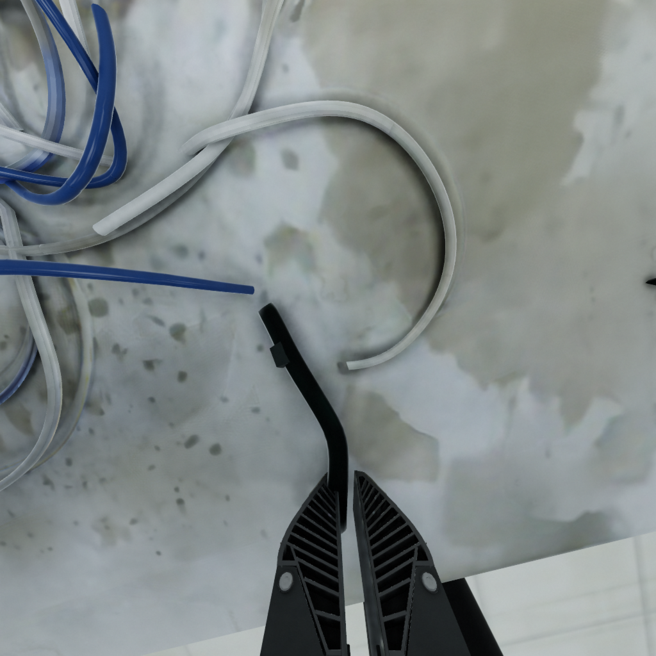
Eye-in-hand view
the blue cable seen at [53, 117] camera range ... 3.7 in
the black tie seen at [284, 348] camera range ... 3.9 in
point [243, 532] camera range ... 5.3 in
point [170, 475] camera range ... 5.1 in
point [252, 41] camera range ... 4.0 in
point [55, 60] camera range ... 3.4 in
